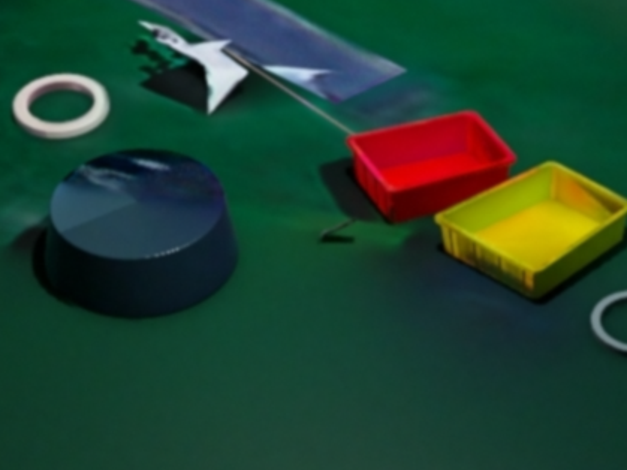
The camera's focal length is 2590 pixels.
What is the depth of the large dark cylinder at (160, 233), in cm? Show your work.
Real span ≈ 19.5 cm
Opposite edges: (47, 233), (236, 233)
Span in the image = 236 − 47 = 189 px
Depth = focal length × real span ÷ span in the image = 2590 × 19.5 ÷ 189 = 267.2 cm
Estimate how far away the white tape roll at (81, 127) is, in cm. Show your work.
Real span ≈ 10.9 cm
Opposite edges: (13, 106), (109, 106)
Span in the image = 109 − 13 = 96 px
Depth = focal length × real span ÷ span in the image = 2590 × 10.9 ÷ 96 = 294.1 cm
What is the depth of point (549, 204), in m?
2.730
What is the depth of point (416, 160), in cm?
280.7
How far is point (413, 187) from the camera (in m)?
2.702
